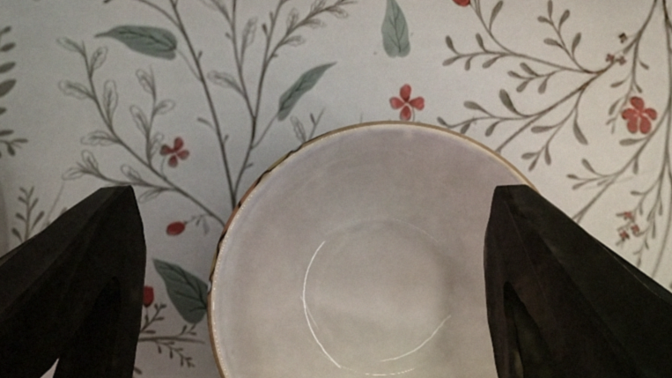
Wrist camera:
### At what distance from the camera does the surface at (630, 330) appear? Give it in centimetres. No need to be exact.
Approximately 6 centimetres.

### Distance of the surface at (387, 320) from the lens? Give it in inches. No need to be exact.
11 inches, roughly.

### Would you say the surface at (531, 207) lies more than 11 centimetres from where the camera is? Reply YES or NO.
NO

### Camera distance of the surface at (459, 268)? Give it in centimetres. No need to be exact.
It's roughly 28 centimetres from the lens.

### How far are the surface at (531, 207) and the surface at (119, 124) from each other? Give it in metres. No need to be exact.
It's about 0.25 metres.

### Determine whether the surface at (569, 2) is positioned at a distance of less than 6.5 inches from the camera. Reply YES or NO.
NO

